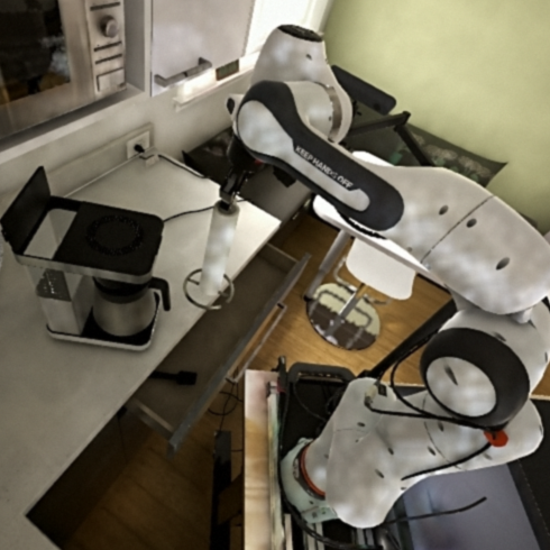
Which is nearer to the camera, would you say: the stool seen at (354, 319) or the coffee maker seen at (118, 322)?
=> The coffee maker
am i right that the spot at (106, 189) is further from camera than the spot at (529, 498)
Yes or no?
=> Yes
Not the pixel distance, the real one: how far is the spot at (192, 392) from the stool seen at (354, 319)?
=> 151 cm
what depth is the spot at (82, 327) at
=> 88 cm
which of the spot at (384, 309) and the spot at (269, 514) does the camera see from farther away
=> The spot at (384, 309)
